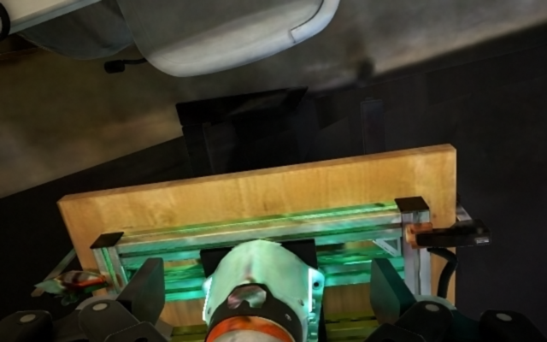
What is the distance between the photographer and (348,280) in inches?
24.21

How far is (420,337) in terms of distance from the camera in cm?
10.0

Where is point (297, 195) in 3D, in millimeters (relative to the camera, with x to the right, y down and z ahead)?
(36, 37, 610)

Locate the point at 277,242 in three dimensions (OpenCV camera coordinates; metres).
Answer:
(0.006, 0.106, 0.595)

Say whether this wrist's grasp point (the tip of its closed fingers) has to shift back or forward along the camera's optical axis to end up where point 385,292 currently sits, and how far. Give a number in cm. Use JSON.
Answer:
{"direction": "back", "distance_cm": 3.4}

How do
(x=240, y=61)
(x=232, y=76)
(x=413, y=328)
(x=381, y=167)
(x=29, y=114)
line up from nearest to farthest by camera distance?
1. (x=413, y=328)
2. (x=381, y=167)
3. (x=240, y=61)
4. (x=232, y=76)
5. (x=29, y=114)

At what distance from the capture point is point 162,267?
165 mm

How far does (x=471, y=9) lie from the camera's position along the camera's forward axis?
1.181m

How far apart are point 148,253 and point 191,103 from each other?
0.707m

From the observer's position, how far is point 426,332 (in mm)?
108

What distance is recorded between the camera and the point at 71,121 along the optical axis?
1.382 meters

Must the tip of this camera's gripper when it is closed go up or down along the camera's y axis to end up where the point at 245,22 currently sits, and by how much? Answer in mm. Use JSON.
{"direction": "up", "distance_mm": 287}

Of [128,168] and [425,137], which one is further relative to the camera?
[128,168]

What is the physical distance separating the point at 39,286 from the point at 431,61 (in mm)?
1175

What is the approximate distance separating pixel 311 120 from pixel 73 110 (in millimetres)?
807

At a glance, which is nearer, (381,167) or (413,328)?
(413,328)

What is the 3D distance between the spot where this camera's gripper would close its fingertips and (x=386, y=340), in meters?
0.087

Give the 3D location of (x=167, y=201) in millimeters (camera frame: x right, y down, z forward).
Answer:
(-164, 47, 625)

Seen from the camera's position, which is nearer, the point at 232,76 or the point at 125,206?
the point at 125,206

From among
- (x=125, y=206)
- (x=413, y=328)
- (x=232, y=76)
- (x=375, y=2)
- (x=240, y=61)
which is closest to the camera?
(x=413, y=328)

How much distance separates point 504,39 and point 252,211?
1.040 m

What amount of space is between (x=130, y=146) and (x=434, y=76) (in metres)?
1.040

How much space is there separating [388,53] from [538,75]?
0.471 m

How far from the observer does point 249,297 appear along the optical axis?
0.489 meters

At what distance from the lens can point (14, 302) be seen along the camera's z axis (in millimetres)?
1706

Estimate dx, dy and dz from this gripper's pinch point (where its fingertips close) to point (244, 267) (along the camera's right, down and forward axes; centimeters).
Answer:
(-3.8, 8.9, 36.9)

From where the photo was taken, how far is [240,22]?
26.00 inches
